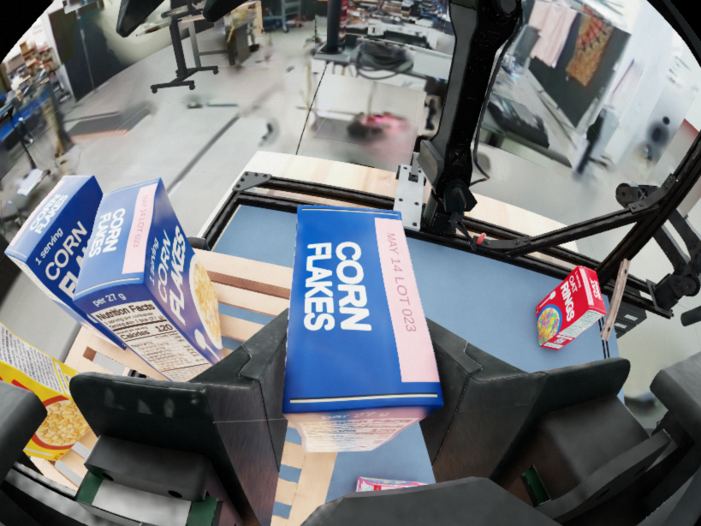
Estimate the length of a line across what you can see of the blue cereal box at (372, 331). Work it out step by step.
Actual span: about 3.8 cm
Edge pixels: (287, 326), (430, 335)
Span in the image = sqrt((430 - 287)^2 + (335 - 326)^2) = 143 px
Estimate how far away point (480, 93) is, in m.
0.29
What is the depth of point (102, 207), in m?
0.13
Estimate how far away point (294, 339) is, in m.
0.08
